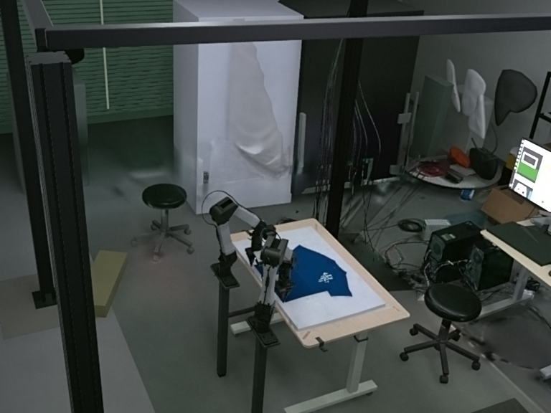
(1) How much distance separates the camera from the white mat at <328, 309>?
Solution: approximately 3.12 metres
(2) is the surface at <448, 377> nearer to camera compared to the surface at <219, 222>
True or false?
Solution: false
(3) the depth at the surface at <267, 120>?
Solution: approximately 4.90 metres
